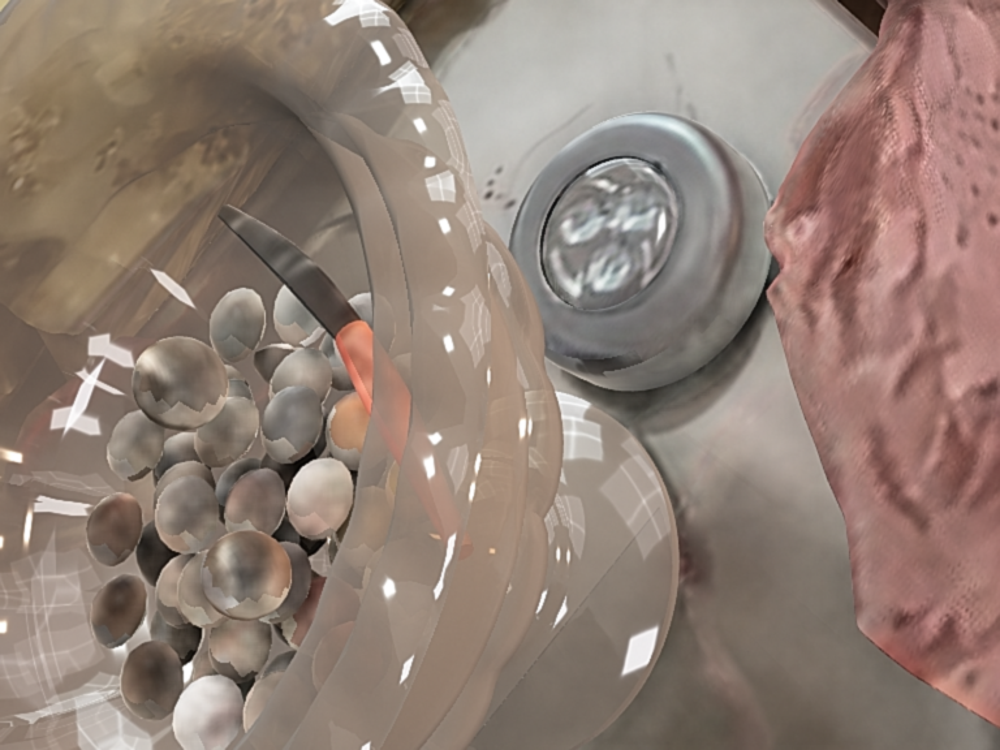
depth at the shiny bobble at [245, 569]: 28.5 centimeters
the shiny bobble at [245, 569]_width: 1.7 centimeters
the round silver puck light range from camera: 37.2 centimeters
